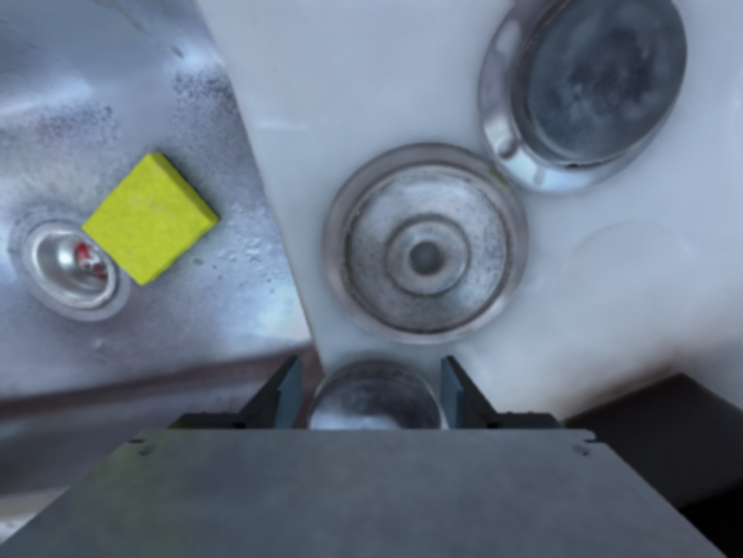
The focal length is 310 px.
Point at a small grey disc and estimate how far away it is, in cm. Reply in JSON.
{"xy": [597, 56], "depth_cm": 11.6}
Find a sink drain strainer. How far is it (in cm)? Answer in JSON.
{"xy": [82, 279], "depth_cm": 36.5}
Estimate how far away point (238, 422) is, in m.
0.11
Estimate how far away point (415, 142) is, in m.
0.15
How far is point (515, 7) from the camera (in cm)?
12.8
